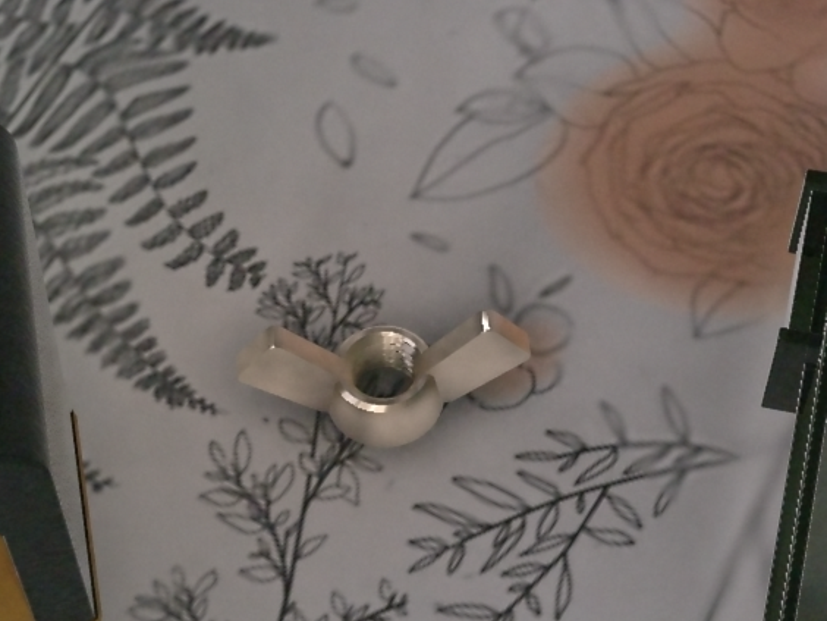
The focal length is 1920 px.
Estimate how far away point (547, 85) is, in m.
0.29
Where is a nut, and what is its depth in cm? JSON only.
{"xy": [442, 364], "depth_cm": 25.4}
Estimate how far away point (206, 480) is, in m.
0.26
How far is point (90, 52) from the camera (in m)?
0.30
